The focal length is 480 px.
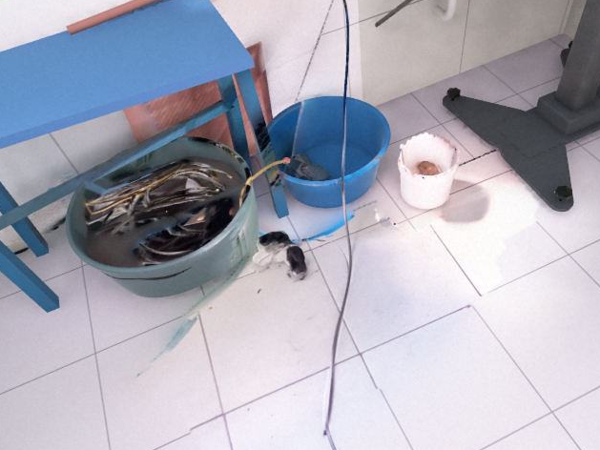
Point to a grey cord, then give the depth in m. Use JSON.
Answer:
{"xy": [342, 184], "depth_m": 1.899}

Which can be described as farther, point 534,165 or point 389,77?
point 389,77

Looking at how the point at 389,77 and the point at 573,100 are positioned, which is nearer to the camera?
the point at 573,100

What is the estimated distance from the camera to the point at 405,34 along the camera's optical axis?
2.282 m

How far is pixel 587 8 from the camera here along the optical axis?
1.830 metres

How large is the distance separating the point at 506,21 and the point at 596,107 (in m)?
0.689

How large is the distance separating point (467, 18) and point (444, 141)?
0.798 m

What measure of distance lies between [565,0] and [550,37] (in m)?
0.203

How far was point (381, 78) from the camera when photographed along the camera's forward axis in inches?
94.75

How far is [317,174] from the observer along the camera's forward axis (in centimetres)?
218.3

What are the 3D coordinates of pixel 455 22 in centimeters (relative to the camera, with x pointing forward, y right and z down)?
(234.5, 75.6, -98.5)

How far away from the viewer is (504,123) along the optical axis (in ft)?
7.298

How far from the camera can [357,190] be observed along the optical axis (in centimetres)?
205.6

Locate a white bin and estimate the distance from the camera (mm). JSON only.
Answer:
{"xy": [417, 196], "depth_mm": 1984}

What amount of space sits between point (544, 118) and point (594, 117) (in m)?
0.205

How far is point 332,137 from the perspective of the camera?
7.776 feet

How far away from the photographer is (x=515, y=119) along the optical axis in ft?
7.315

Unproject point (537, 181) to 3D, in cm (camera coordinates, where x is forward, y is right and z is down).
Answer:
(198.5, 99.4, -18.3)
